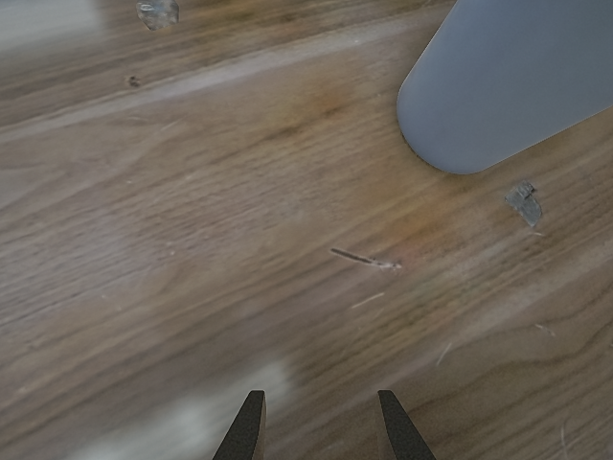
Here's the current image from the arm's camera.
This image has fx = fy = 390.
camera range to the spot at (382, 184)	8 inches.
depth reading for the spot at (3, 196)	7 inches.
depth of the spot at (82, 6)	8 inches.
